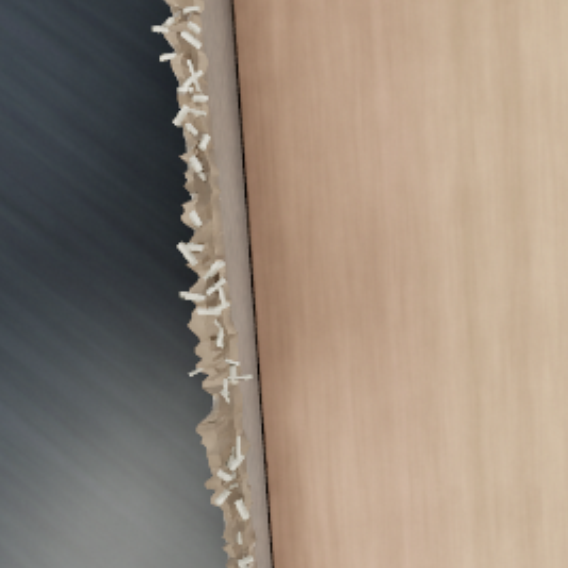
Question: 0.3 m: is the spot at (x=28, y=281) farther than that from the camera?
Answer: no

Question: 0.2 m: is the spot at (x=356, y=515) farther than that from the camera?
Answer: no

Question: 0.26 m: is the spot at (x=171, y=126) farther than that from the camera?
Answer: no

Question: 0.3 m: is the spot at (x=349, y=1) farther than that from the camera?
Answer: no

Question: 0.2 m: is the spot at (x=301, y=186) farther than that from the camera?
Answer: no

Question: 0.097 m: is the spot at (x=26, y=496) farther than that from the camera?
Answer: yes

